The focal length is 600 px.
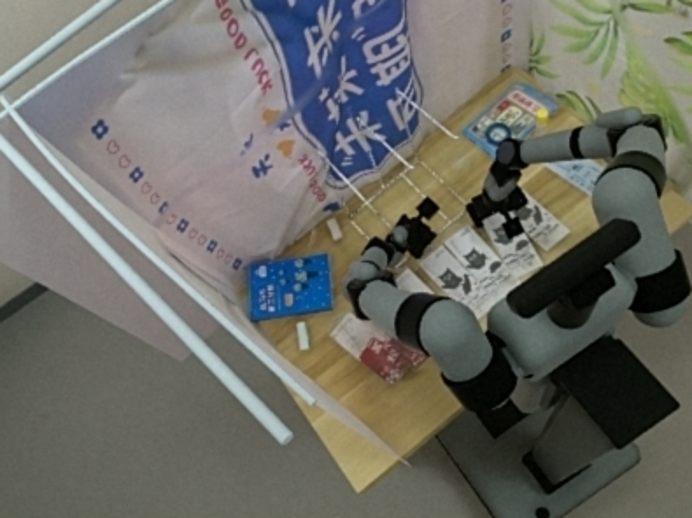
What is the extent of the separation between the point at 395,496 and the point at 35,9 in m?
1.897

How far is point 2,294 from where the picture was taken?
2.573m

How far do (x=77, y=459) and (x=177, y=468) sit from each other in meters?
0.437

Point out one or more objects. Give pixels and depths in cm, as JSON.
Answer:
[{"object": "colourful book", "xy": [503, 111], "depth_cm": 165.5}, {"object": "red white ruler packet", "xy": [347, 331], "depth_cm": 149.6}, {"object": "white owl ruler packet", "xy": [473, 254], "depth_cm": 150.5}, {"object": "blue book", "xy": [284, 289], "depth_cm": 157.7}]

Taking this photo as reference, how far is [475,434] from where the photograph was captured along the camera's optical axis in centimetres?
184.3

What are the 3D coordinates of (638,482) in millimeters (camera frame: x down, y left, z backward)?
(718, -938, -1858)

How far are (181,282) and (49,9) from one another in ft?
5.013

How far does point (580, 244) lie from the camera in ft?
2.430

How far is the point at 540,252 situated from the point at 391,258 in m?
0.410

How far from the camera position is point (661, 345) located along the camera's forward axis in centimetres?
201.6

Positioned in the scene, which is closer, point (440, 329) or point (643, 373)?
point (440, 329)

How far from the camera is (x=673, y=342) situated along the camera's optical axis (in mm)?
2012

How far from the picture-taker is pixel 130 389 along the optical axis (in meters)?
2.397

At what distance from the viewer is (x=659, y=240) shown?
2.733ft

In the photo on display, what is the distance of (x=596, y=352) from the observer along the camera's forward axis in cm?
88.4

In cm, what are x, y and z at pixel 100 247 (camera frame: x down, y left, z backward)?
(-1.2, 30.8, -75.9)

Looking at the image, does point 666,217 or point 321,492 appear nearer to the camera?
point 666,217

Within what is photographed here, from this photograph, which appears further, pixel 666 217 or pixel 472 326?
pixel 666 217
